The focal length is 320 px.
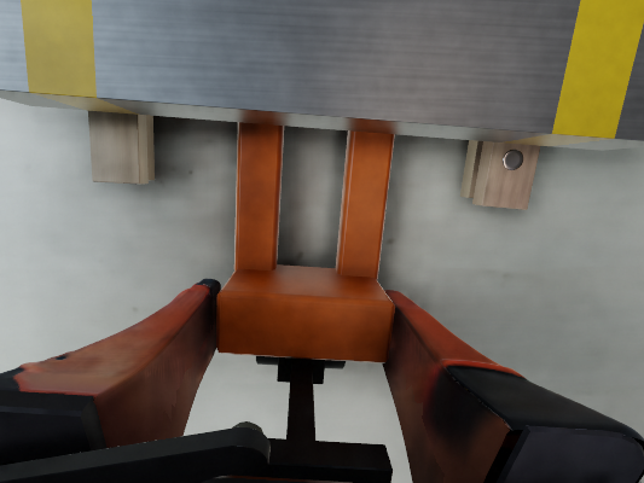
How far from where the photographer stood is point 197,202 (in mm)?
131

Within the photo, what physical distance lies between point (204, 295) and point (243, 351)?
2.2cm

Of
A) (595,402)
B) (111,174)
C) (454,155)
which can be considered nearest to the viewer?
(111,174)

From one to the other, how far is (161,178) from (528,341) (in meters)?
0.177

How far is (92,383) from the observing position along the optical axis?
0.171 ft

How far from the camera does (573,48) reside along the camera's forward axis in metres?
0.090

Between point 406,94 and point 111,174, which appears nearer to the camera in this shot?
point 406,94

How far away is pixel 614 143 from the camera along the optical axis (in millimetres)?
103

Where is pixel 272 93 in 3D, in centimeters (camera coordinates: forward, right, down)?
(8.7, -1.4, -4.0)

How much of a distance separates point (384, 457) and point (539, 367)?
0.396 feet

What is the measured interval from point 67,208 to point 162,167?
4.4 centimetres

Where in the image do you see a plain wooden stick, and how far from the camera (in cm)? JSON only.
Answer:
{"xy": [127, 166], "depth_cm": 11.1}

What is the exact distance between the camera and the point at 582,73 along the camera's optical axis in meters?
0.091

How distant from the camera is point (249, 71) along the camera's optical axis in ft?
0.280

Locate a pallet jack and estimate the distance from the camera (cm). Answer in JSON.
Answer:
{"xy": [324, 306], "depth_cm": 9.9}

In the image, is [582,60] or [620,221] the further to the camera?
[620,221]

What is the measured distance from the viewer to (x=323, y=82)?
3.43 inches

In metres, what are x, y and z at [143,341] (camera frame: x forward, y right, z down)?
(0.073, -0.042, 0.023)

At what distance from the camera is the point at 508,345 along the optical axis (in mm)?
153
